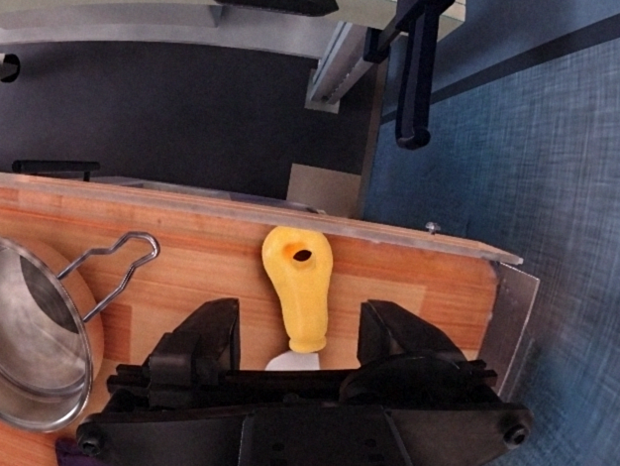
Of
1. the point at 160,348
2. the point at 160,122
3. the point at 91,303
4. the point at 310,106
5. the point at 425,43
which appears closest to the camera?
the point at 160,348

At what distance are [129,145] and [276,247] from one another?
0.604 metres

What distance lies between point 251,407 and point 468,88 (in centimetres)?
34.1

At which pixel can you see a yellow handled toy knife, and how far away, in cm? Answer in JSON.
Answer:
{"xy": [303, 302], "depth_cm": 15.4}

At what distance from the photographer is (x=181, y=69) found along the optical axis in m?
0.631

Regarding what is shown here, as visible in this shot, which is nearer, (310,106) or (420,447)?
(420,447)

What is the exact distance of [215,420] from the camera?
66 mm

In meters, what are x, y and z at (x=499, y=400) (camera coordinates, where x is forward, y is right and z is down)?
(0.082, 0.047, 0.040)

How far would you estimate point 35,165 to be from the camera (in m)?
0.287

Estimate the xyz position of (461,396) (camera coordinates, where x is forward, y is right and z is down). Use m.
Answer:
(0.081, 0.036, 0.037)

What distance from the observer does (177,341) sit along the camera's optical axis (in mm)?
87

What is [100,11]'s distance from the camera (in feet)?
1.259

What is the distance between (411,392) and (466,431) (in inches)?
0.75

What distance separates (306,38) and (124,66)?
0.369 meters

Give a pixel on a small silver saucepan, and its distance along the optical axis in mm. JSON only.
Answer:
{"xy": [35, 345], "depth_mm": 160}

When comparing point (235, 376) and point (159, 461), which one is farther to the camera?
point (235, 376)

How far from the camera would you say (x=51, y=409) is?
152mm

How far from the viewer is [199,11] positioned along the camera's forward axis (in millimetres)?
393

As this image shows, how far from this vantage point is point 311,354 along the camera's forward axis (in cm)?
16.6
